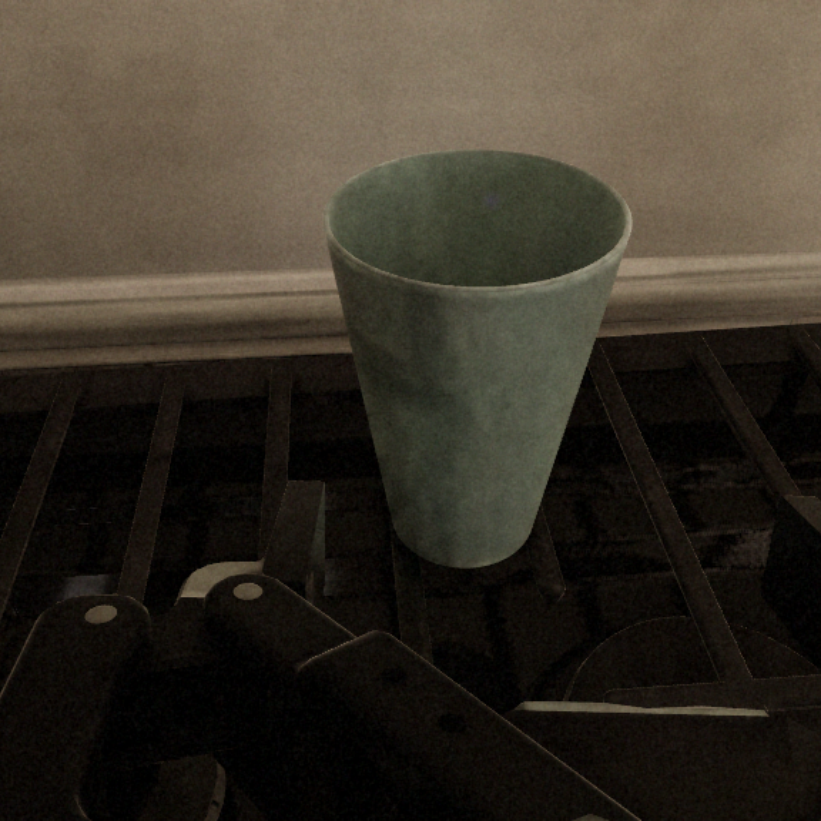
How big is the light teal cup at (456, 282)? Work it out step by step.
Actual span ≈ 12.3 cm
Endpoints: (386, 494), (501, 149)
Span in pixels = √((501 - 386)² + (494 - 149)²) = 364 px
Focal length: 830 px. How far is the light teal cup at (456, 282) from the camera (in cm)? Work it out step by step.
Distance = focal length × actual span / span in pixels = 830 × 12.3 / 364 = 28.0 cm
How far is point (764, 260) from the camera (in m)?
0.485
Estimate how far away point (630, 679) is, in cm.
30.3
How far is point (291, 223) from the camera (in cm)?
45.9
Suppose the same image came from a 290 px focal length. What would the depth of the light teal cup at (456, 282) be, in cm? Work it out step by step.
Distance = focal length × actual span / span in pixels = 290 × 12.3 / 364 = 9.8 cm
